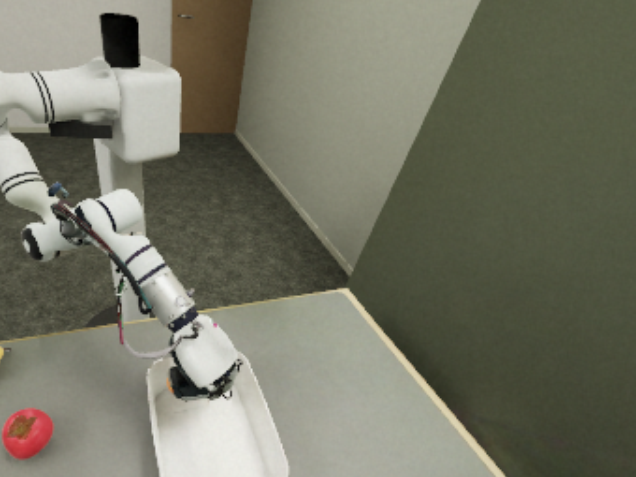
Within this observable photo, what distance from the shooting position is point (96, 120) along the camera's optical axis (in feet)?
2.223

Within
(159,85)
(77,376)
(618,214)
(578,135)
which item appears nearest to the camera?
(77,376)

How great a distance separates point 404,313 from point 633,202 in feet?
2.103

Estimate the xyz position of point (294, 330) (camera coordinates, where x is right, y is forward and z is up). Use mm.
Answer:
(-78, 892, -245)

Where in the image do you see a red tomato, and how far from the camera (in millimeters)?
[21, 429], 416 millimeters

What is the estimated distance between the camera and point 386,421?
2.468ft

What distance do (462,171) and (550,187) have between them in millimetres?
229

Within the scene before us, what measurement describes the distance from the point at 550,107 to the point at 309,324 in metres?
0.718

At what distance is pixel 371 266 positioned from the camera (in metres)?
1.526

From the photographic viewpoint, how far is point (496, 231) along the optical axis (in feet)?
3.734

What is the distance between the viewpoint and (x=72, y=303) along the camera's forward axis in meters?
1.592

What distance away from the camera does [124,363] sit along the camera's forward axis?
64.4 centimetres

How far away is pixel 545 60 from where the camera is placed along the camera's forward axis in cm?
106.5

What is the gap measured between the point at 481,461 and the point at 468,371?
455 mm

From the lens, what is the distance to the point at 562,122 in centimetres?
103.3

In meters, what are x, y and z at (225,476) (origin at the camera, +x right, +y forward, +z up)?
(-0.164, 0.535, -0.423)

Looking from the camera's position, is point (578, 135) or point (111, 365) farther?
point (578, 135)

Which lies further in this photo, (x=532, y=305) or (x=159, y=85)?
(x=532, y=305)
